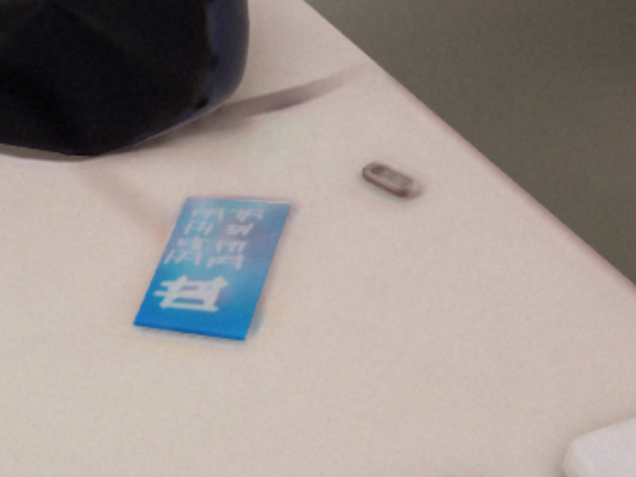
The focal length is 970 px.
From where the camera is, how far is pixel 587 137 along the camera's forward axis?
2.250 meters

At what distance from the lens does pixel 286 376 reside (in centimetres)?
63.7

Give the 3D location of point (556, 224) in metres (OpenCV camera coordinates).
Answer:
(0.185, -0.011, 0.772)

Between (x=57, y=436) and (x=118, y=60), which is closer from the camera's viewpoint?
(x=57, y=436)

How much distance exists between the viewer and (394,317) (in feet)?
2.246

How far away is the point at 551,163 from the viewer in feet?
7.110

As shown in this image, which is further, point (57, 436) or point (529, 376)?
point (529, 376)

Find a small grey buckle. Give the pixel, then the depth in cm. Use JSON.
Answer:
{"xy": [409, 192], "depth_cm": 78.3}

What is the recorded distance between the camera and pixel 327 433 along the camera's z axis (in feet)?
1.984

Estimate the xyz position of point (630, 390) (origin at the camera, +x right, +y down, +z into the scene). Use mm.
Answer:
(200, 98, 647)

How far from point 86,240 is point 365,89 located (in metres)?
0.317

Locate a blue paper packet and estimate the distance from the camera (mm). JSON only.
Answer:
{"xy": [195, 270], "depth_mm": 699}

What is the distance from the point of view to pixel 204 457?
58.5 cm

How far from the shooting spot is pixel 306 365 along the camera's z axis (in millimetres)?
646

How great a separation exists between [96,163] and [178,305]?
0.624ft

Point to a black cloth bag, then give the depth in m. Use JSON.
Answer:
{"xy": [74, 4], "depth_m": 0.844}

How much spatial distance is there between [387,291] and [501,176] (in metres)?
0.176

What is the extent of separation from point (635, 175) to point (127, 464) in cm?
178.2

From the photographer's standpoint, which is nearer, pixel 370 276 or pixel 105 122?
pixel 370 276

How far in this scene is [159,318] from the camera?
66.2 cm
